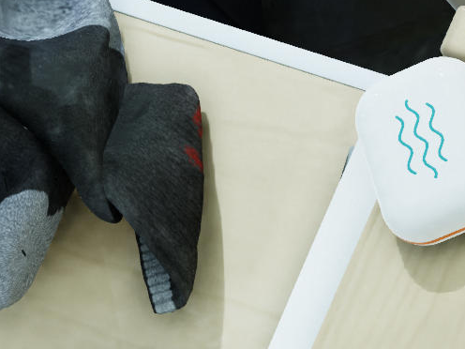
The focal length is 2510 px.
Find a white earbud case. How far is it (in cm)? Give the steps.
Pixel: (406, 149)
Edges: (407, 67), (458, 234)
Size in the image = √((458 - 407)² + (234 - 67)²) = 175 px
Actual size ≈ 5.8 cm
Distance = focal length · actual size / size in the image = 2510 · 5.8 / 175 = 83.2 cm
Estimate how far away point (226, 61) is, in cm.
93.2
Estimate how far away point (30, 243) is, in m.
0.886
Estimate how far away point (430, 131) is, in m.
0.813
